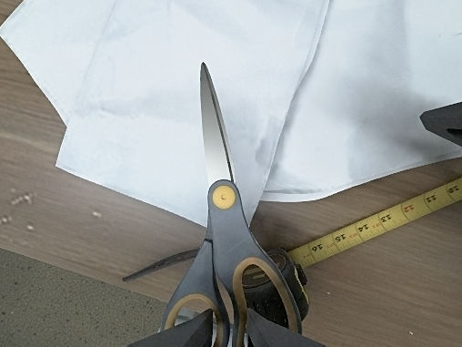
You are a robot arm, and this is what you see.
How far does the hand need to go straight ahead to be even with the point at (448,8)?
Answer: 4.9 centimeters forward.
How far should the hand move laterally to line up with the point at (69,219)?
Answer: That's 16.9 centimeters to the left.
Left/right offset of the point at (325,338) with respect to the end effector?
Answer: My estimate is 9.3 centimeters to the right.
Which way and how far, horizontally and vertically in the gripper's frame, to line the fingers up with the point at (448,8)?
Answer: Shift 21.1 centimeters to the right and 25.2 centimeters up.
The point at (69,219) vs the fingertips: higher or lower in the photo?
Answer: The point at (69,219) is higher in the photo.
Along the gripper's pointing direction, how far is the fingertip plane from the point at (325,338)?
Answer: About 8.5 centimeters, forward only.
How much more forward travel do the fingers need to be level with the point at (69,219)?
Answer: I'd say 8.5 centimeters.
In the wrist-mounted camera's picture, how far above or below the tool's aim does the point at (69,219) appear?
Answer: A correction of 4.6 centimeters up.
